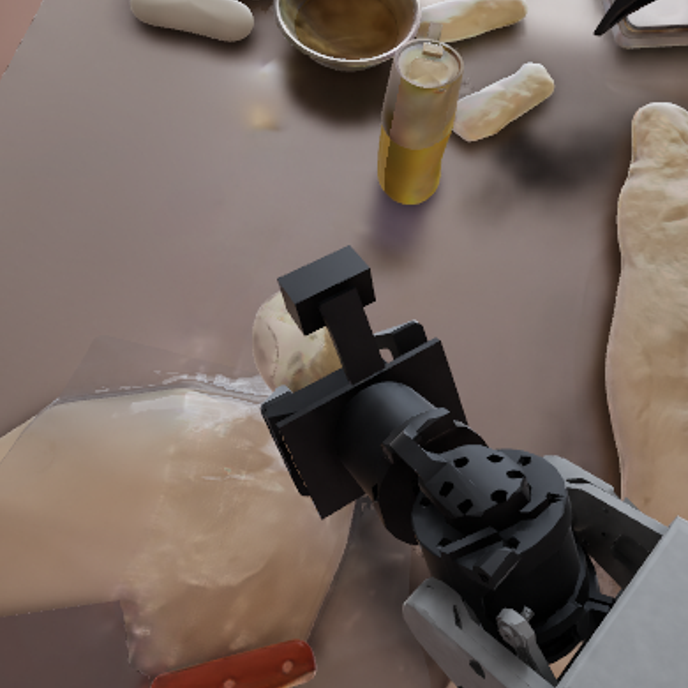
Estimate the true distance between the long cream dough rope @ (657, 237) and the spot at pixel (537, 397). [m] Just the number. 0.205
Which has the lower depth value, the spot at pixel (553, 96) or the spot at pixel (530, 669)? spot at pixel (530, 669)
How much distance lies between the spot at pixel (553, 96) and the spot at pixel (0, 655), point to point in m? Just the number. 0.729
